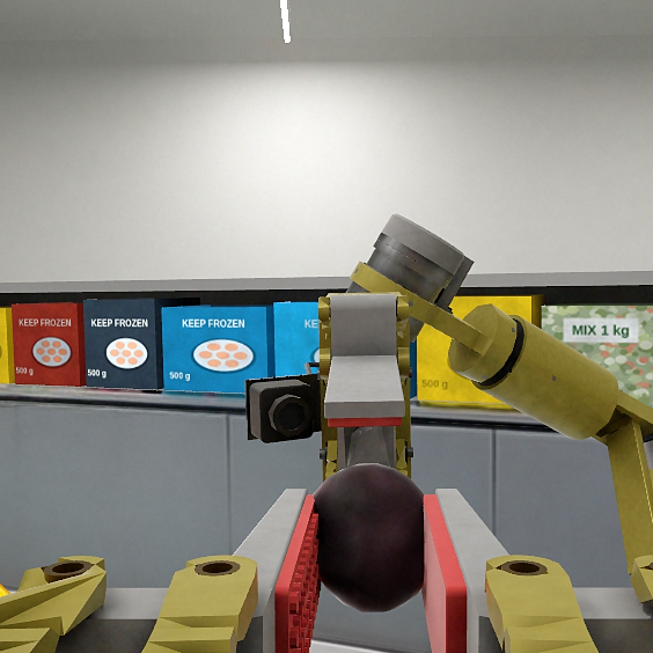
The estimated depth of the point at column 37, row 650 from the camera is 8.3 centimeters.
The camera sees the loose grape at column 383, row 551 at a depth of 15.4 centimeters.
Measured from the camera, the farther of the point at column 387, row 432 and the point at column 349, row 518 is the point at column 387, row 432.
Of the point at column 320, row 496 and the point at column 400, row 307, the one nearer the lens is the point at column 320, row 496.
